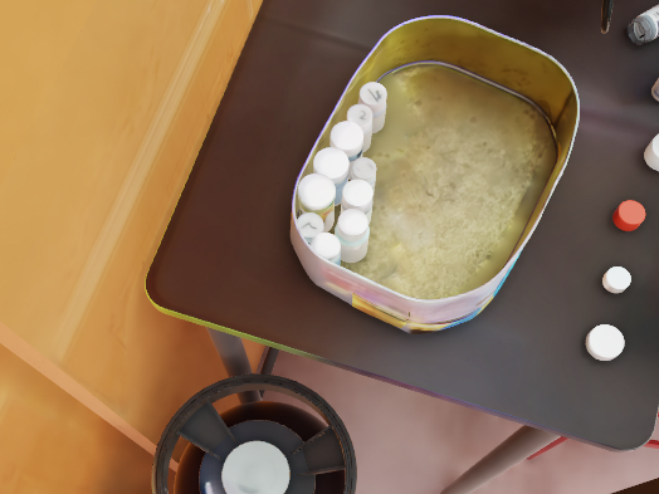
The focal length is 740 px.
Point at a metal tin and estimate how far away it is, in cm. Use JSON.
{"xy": [512, 135], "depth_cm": 77.3}
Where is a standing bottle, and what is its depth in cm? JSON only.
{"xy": [320, 186], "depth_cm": 68.5}
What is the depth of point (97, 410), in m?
0.81
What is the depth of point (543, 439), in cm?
76.8
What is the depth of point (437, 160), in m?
0.76
